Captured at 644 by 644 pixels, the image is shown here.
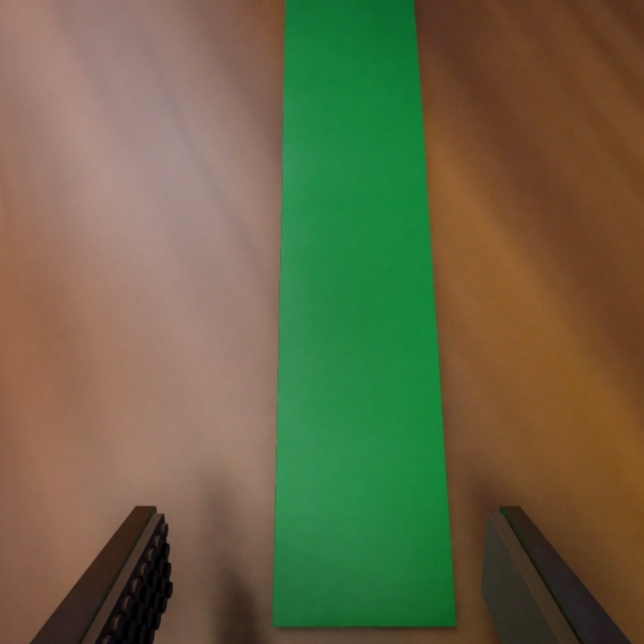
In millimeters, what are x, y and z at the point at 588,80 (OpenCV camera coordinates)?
(100, -90, 183)

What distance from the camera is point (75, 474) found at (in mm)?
145

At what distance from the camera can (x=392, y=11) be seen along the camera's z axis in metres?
0.188

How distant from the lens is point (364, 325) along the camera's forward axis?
0.154 metres

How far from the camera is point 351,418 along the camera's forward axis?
5.80 inches

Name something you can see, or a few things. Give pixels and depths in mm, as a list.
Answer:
- green band (344, 420): 147 mm

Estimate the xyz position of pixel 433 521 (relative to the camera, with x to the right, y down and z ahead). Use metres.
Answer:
(0.032, 0.057, 0.139)

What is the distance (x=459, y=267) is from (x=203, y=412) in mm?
95

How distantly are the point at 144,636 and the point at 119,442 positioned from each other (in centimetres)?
6.6

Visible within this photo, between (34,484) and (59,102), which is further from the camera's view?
(59,102)

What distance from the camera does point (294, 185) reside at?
0.168 m

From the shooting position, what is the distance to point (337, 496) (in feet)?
0.464

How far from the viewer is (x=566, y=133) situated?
177mm

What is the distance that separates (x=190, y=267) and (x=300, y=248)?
37mm

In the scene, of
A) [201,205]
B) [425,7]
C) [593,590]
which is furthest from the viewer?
[425,7]

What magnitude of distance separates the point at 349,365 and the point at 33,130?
5.58 inches

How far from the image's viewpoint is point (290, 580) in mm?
135

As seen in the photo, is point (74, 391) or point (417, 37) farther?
point (417, 37)
